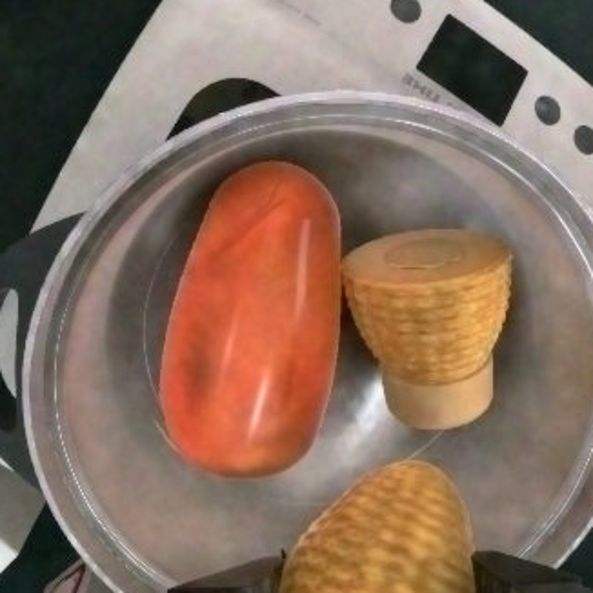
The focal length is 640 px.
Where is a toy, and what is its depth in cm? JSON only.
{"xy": [391, 291], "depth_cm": 12.4}
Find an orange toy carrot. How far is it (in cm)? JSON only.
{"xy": [266, 284], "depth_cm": 12.0}
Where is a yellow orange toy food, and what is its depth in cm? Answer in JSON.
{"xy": [382, 575], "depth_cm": 9.7}
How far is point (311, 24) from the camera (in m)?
0.15
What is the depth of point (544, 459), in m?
0.14
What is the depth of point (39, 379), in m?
0.10
